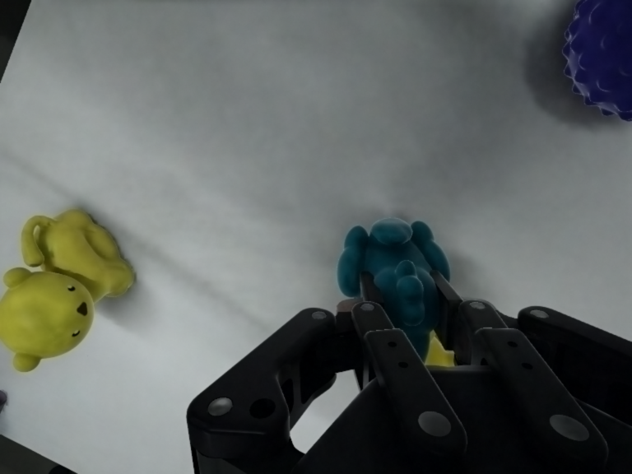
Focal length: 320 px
Operator: Taking the yellow animal toy @ column 43, row 311 as the closer one, how much farther is point column 144, row 348 in millimetres? Return JSON.
Robot: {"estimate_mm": 88}
Operator: Which of point column 418, row 273 and point column 62, row 289 is the camera farther from? Return JSON.
Robot: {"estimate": "point column 62, row 289"}
Operator: I need to know which is nearer the camera, point column 568, row 368 or point column 191, row 90. Return JSON.
Robot: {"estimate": "point column 568, row 368"}
Operator: the depth at point column 178, row 195 in millimetres? Return JSON.
Robot: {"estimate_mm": 220}
Operator: So how far away from us is point column 61, row 206 in this picture in millimetres? Return JSON.
Robot: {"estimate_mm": 225}
Operator: The yellow animal toy @ column 43, row 311 to point column 418, row 273, how far in millimetres? Return JSON.
Robot: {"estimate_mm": 188}
Operator: What's the distance between point column 62, row 289 and point column 178, row 195 in millimetres? Return JSON.
Robot: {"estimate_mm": 84}
